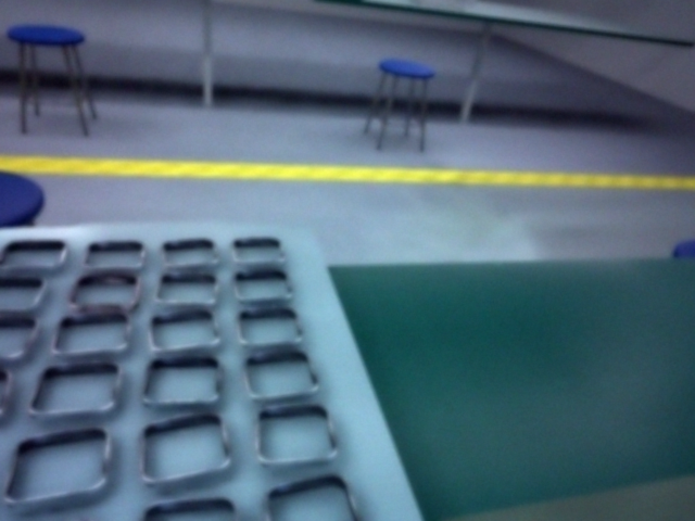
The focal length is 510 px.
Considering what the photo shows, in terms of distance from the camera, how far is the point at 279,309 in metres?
0.366

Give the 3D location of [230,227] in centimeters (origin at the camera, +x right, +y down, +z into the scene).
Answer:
(-10.8, -3.1, 47.4)

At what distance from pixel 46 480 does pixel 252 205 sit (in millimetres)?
1839

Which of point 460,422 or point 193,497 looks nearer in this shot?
point 193,497

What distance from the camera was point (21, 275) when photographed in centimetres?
36.9

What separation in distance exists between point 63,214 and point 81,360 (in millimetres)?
1718

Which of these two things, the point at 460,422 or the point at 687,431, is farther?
the point at 687,431

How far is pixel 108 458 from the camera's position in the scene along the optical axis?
0.823 feet

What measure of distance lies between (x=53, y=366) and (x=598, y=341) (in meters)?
0.431

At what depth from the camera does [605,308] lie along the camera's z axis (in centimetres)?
51.0

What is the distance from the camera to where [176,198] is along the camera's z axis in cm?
200.8

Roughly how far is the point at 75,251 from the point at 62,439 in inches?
7.57

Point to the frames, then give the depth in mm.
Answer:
(333, 481), 260 mm

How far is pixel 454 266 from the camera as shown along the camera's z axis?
0.540 m

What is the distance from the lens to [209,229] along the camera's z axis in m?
0.464

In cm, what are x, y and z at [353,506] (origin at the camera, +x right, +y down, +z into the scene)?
(0.3, 11.9, 24.7)

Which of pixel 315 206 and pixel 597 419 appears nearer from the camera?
pixel 597 419

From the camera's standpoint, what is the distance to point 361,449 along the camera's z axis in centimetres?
29.0
